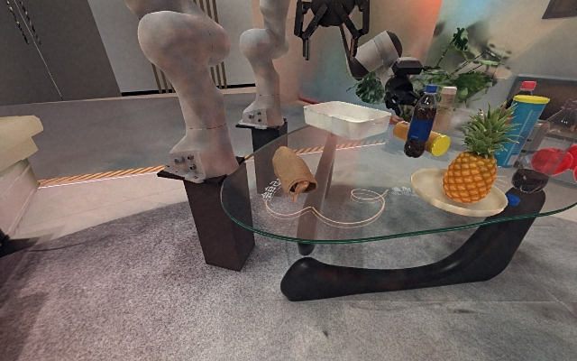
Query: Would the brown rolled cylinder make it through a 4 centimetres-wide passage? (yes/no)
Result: no
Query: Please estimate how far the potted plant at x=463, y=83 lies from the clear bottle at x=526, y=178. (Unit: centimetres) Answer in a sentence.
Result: It comes to 132.4 centimetres.
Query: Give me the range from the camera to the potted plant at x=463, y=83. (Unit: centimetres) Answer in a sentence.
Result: The potted plant at x=463, y=83 sits about 154.7 centimetres away.
